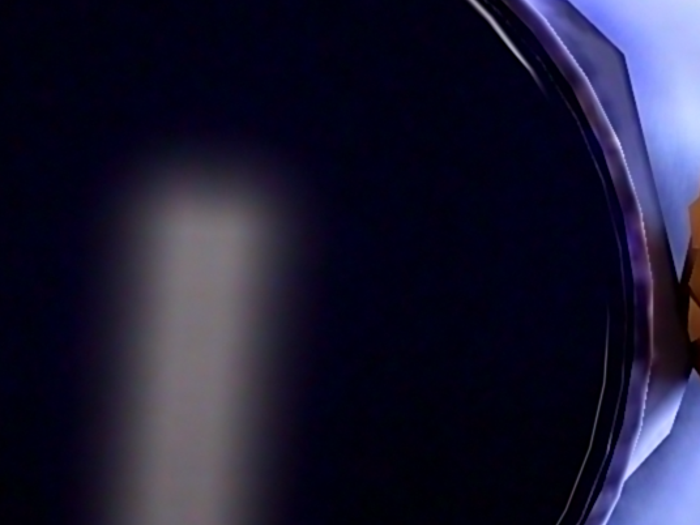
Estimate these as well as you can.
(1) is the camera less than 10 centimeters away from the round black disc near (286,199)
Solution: Yep
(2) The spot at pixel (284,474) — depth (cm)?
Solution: Approx. 5.6 centimeters
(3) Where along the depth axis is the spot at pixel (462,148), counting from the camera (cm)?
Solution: Approx. 5.8 centimeters
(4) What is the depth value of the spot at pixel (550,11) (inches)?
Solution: Approx. 2.5 inches
